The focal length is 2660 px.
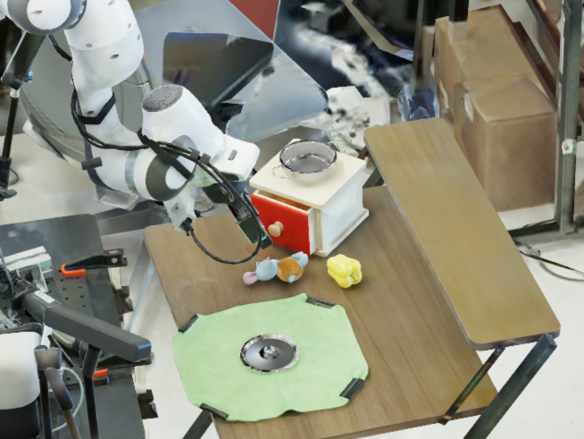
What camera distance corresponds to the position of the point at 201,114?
422.9cm

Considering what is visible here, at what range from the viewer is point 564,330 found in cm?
549.9

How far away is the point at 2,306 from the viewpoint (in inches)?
170.37

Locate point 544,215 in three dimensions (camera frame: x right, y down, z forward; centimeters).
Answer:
(55.1, -0.8, 582.0)

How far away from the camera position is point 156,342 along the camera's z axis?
18.008ft

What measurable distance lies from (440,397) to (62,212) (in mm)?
1799

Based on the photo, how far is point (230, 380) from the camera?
14.076 ft

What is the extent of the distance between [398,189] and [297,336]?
0.32m

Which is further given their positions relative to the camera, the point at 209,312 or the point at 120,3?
the point at 209,312

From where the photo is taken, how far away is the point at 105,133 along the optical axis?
4.25m

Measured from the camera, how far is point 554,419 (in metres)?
5.27

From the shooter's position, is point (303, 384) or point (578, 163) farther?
point (578, 163)

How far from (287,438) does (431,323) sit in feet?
1.22

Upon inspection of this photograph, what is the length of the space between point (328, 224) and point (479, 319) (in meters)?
0.44

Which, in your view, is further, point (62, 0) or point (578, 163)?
point (578, 163)

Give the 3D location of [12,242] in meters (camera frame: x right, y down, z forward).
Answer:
(-0.470, 0.039, 4.487)

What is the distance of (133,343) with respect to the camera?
3737mm

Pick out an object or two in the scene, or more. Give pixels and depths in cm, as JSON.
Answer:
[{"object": "silver pot lid", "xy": [255, 359], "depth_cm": 432.5}, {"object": "green cloth", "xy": [235, 392], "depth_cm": 426.6}, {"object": "plush toy", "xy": [293, 263], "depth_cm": 449.5}, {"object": "yellow toy bell pepper", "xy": [341, 265], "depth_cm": 446.6}]
